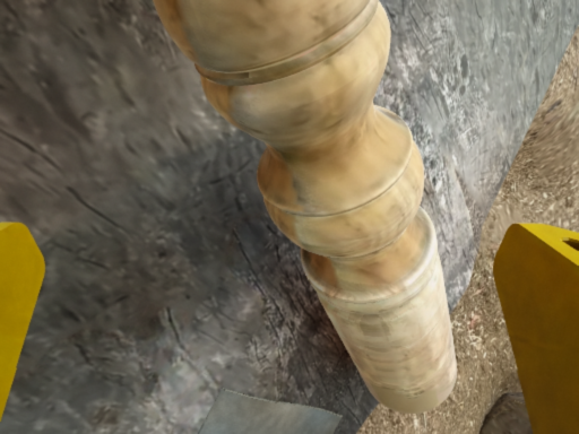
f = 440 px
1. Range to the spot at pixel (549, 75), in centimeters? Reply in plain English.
The range from the camera to the spot at pixel (549, 75) is 50.8 centimeters.
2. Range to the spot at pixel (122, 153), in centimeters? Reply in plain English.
The range from the camera to the spot at pixel (122, 153) is 23.0 centimeters.
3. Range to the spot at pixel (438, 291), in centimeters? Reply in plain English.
The range from the camera to the spot at pixel (438, 291) is 25.9 centimeters.
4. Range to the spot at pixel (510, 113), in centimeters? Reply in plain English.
The range from the camera to the spot at pixel (510, 113) is 47.3 centimeters.
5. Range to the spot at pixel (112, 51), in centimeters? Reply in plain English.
The range from the camera to the spot at pixel (112, 51) is 21.6 centimeters.
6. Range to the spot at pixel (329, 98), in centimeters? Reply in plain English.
The range from the camera to the spot at pixel (329, 98) is 14.9 centimeters.
